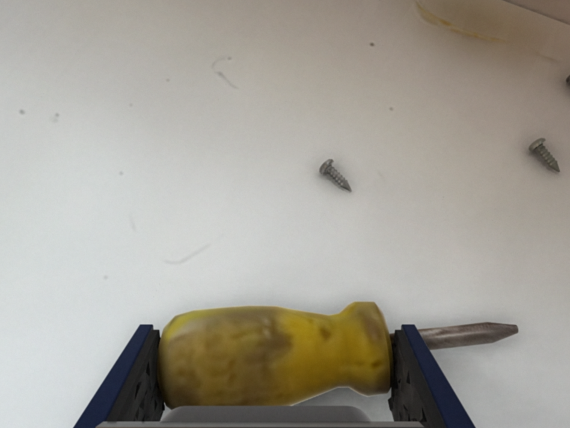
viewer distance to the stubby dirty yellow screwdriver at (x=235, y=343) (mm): 145
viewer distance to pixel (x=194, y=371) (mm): 142
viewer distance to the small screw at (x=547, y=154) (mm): 214
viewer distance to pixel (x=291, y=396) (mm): 148
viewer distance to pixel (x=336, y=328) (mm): 153
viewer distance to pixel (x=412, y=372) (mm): 133
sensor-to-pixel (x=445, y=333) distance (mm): 159
